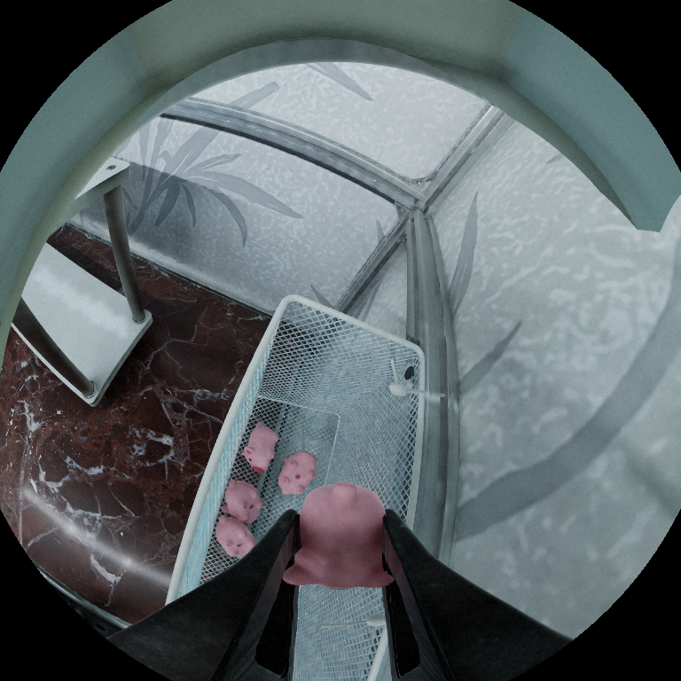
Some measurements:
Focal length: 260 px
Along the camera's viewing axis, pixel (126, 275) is 27 cm out.
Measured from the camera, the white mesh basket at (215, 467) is 9 cm away.
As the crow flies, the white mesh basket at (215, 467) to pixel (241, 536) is 15 cm.
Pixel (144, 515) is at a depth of 27 cm.
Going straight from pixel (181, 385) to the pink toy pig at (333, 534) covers 46 cm.
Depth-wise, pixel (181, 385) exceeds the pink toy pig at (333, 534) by 35 cm.
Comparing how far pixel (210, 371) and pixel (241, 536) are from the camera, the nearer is pixel (241, 536).
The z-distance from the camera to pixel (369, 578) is 6 cm.
